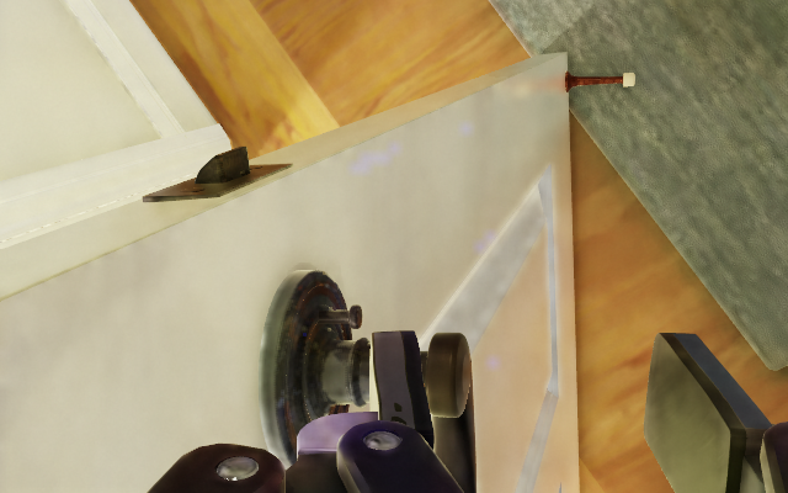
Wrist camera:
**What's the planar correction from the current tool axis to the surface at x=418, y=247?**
Left 0.1cm and down 5.6cm.

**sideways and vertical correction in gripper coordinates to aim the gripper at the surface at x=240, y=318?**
Left 6.3cm and down 2.1cm.

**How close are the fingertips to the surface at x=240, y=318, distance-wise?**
11.3cm.

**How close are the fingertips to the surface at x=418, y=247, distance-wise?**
27.7cm.

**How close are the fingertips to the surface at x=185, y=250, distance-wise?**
10.0cm.

